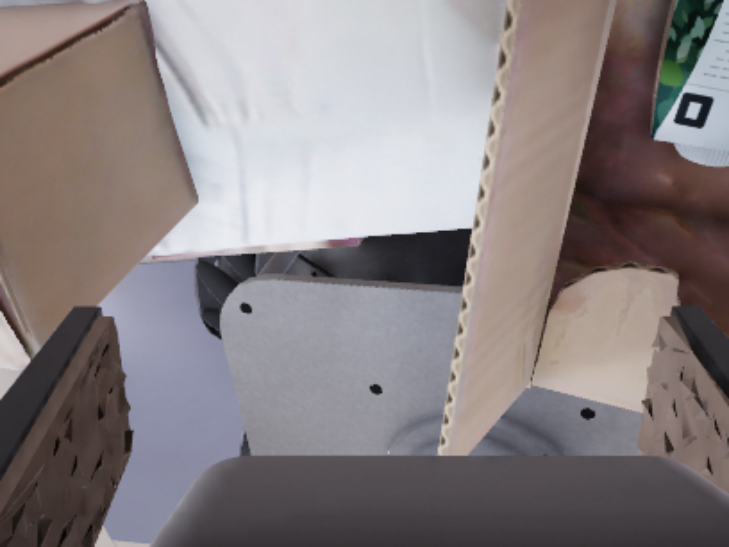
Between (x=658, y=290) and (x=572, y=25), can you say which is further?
(x=658, y=290)

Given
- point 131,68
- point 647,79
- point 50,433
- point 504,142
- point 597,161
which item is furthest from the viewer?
point 131,68

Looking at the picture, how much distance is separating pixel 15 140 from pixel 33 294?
62 millimetres

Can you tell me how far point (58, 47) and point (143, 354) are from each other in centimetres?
98.9

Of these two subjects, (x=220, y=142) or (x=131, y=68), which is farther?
(x=220, y=142)

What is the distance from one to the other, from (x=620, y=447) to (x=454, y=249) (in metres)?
0.24

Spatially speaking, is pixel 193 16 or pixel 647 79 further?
pixel 193 16

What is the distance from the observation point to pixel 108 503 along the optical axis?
0.376 feet

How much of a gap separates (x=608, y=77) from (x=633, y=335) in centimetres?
14.1

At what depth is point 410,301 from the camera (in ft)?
2.25

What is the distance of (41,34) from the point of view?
35.1 centimetres

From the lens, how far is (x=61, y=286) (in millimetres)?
344

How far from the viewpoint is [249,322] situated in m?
0.76

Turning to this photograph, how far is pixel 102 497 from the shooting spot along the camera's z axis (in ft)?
0.37

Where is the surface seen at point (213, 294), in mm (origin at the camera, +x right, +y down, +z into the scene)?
(-165, 22, 893)

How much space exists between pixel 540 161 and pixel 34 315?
0.23 metres

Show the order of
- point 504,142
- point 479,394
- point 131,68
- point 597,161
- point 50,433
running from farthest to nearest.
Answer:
point 131,68 → point 597,161 → point 479,394 → point 504,142 → point 50,433

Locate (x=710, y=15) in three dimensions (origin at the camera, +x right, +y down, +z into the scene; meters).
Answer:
(0.113, -0.084, 0.265)

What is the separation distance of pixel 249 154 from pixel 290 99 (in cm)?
4.1

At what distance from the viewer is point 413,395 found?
2.433 feet

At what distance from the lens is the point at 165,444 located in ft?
4.51

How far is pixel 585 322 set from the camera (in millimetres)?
242

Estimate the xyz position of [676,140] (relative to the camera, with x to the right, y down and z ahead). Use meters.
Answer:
(0.112, -0.048, 0.292)
